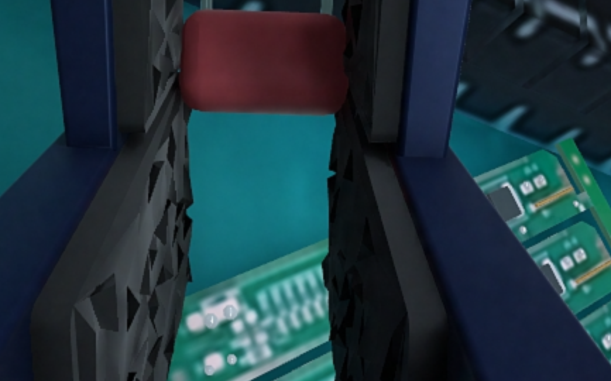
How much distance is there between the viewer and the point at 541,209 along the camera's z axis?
16.5 cm

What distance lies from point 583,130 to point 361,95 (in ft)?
0.41

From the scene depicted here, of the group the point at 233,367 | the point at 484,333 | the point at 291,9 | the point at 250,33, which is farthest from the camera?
the point at 291,9

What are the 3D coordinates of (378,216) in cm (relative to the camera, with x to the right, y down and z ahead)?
(0.5, 0.2, 5.2)

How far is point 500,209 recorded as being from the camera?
0.16m

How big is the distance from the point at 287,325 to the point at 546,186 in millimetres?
70

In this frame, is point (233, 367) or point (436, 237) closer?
point (436, 237)

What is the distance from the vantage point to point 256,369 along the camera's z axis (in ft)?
0.40

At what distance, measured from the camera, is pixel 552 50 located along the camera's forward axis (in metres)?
0.15

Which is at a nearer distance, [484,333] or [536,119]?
[484,333]

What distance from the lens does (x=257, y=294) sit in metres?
0.13

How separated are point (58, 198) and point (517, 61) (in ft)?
0.41

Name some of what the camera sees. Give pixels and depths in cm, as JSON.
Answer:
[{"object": "green circuit board panel", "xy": [586, 274], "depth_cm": 16.4}, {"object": "red capacitor", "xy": [244, 54], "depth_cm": 7.7}]

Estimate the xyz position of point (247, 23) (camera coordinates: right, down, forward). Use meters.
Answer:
(-0.006, -0.016, 0.078)

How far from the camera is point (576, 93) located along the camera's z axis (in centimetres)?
16.6

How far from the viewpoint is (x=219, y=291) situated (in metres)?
0.12

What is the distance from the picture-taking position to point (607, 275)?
0.549 ft
